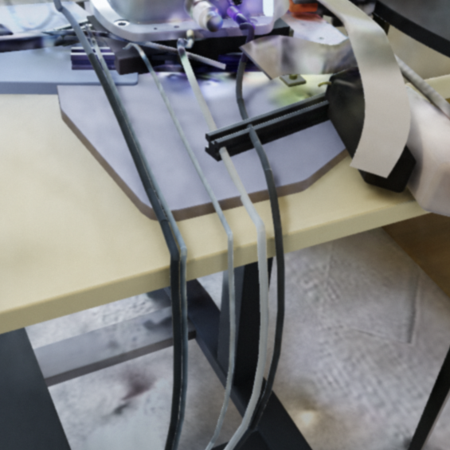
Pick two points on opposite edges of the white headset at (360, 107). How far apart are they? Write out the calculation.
Real size: about 9.2 cm
Endpoints: (336, 131), (406, 64)
Size in the image = sqrt((406 - 336)^2 + (131 - 64)^2) = 97 px
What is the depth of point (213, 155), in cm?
62.7
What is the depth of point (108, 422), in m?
1.290
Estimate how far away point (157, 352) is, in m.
1.419
